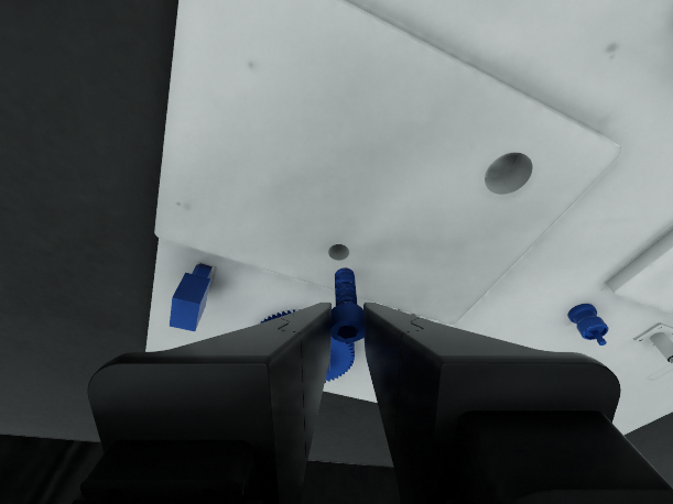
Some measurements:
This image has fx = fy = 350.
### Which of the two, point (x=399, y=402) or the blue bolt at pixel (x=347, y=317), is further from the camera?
The blue bolt at pixel (x=347, y=317)

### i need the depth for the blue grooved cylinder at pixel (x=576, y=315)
0.190 m

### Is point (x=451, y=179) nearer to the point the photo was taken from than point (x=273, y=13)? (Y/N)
N

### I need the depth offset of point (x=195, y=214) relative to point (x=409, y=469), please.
0.068 m

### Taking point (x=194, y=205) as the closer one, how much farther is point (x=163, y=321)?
0.067 m

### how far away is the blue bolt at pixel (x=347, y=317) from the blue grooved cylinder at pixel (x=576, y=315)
0.150 m

